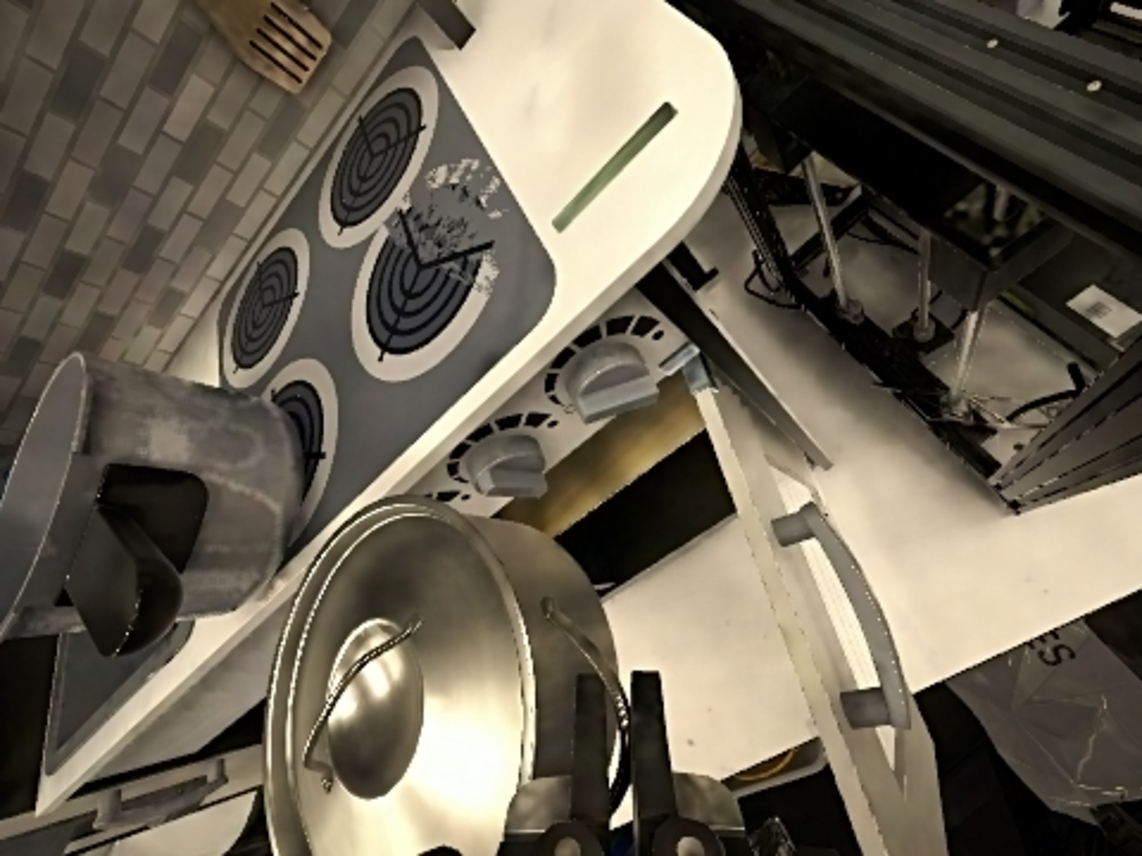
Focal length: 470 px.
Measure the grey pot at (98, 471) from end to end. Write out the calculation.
True span: about 14.2 cm
Edge pixels: (2, 492), (280, 563)
Span in the image = sqrt((280 - 2)^2 + (563 - 492)^2) = 287 px
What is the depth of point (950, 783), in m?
1.055
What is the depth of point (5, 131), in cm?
27.1
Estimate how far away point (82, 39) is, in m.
0.256
